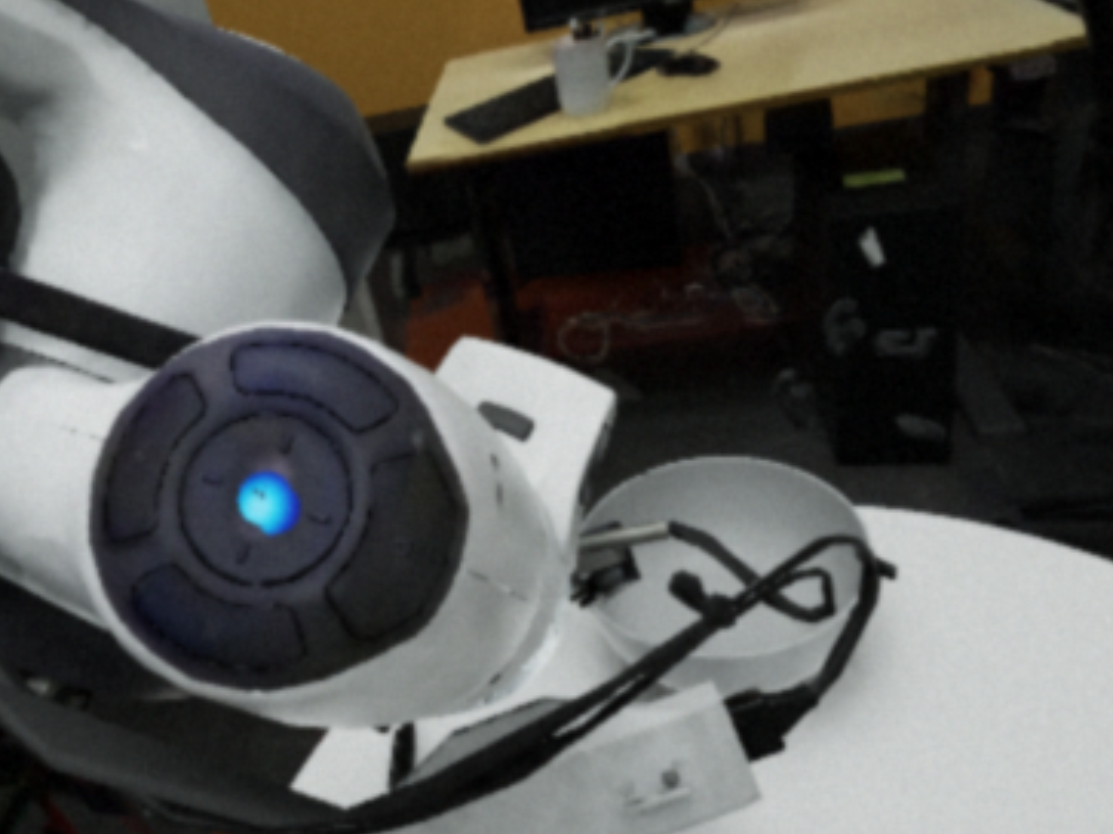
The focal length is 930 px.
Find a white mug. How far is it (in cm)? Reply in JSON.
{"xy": [587, 65], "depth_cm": 151.2}
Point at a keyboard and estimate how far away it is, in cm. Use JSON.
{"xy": [519, 108], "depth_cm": 163.4}
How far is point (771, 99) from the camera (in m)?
1.455
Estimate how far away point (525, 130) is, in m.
1.578
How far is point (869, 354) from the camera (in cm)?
163.3
